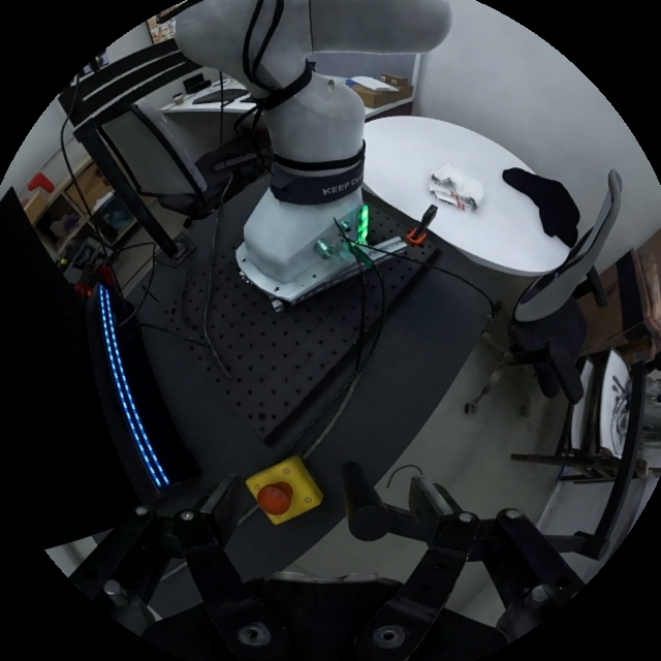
<question>Please tell me the depth of the stop button as seen from the camera. (Unit: mm)</question>
<answer>225 mm</answer>
<question>Estimate the distance between the fingertips and the spot at pixel 378,234. (Unit: mm)</question>
<answer>429 mm</answer>
<question>State the lateral offset of the stop button with respect to the gripper tips. (Unit: mm)</question>
<answer>left 54 mm</answer>
